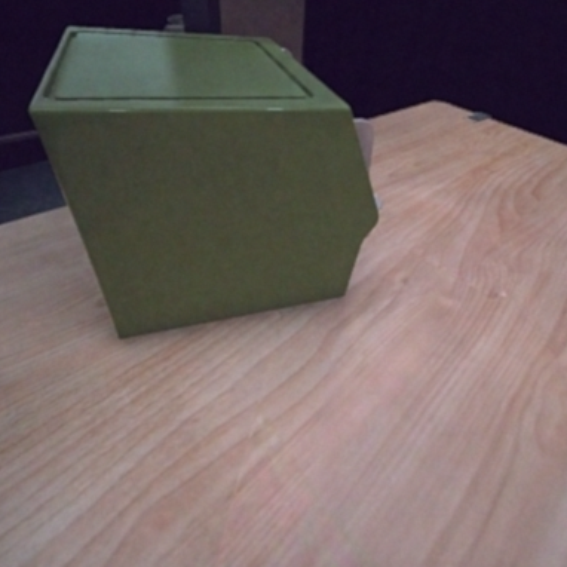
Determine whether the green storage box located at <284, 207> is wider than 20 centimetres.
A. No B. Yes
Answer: A
